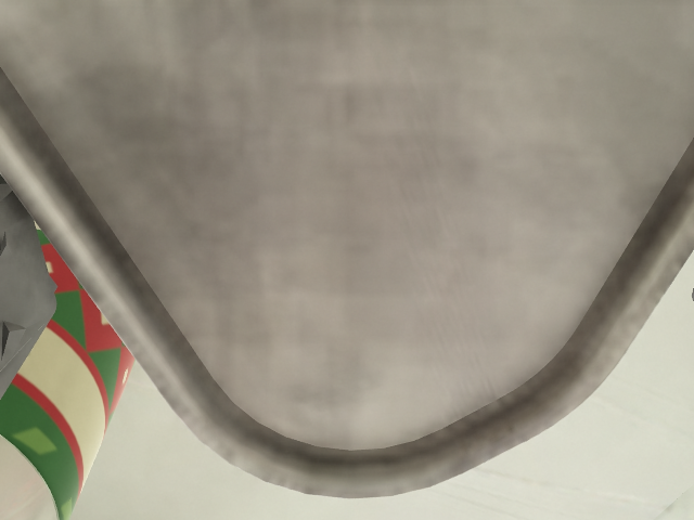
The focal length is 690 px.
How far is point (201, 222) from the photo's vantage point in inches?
2.61

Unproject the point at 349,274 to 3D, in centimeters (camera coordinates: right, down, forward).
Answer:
(0.0, 0.1, 6.9)

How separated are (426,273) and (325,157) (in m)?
0.016

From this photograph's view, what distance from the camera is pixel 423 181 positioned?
6.4 centimetres

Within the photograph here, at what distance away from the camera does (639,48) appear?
60 mm

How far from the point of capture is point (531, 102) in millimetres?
62

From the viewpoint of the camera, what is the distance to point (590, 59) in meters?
0.060

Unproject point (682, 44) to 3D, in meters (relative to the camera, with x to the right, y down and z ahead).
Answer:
(0.030, -0.019, 0.061)

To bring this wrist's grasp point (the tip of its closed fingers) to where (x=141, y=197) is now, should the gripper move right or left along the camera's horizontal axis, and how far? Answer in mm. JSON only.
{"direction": "left", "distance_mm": 22}

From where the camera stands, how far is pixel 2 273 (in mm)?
62

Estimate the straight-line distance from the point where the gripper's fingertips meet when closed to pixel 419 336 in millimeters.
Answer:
11

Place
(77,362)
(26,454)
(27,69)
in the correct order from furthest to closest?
(77,362), (26,454), (27,69)

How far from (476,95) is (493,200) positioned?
10mm

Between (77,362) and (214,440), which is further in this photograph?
(77,362)

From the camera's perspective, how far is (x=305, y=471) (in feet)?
0.258

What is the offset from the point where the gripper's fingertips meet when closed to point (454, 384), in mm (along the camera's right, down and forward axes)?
(9, 16, 4)

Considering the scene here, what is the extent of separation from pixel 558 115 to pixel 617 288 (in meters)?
0.020

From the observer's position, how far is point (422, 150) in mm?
63

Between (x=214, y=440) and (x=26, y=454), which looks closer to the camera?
(x=214, y=440)

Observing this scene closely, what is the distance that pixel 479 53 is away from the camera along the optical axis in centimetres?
5.9

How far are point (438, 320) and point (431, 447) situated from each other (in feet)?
0.056

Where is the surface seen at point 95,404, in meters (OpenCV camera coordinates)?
(-0.073, 0.042, 0.200)

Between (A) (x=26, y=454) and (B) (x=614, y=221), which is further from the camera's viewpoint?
(A) (x=26, y=454)

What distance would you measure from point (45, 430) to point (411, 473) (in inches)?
4.98

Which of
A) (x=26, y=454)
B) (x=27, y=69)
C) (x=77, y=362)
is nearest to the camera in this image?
(x=27, y=69)

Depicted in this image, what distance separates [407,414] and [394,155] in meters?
0.030

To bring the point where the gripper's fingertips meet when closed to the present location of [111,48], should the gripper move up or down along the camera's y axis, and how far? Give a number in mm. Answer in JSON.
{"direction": "up", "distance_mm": 16}
